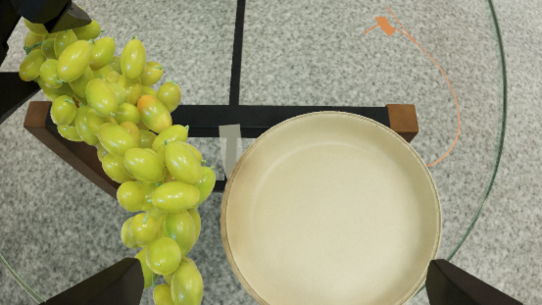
Lateral offset, tool tip to the cream plate @ x=364, y=237 in centimeters? Use signs: + is left. -> -6.9
Determine the axial distance between the fingertips and the spot at pixel x=322, y=241. Give it in centimeters. -> 20.4
Tell me whether the jaws would still fall short of the cream plate @ x=364, y=237 once pushed 30 cm along their axis. Answer yes or no. -> no
How far should the end effector advance along its axis to be level with the spot at pixel x=265, y=247 in centimeters? -> 19.8
